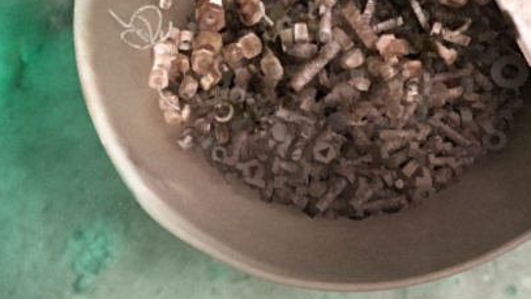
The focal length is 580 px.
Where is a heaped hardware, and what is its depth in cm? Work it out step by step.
Position in the image: (469, 120)
Edge pixels: (472, 103), (484, 160)
Size in the image = √((484 - 472)² + (160 - 103)²) = 58 px
Physical size ≈ 3.9 cm
Distance = focal length · physical size / size in the image = 580 · 3.9 / 58 = 39.0 cm
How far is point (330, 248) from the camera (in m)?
0.360
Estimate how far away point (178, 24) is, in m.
0.429
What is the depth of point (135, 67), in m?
0.394
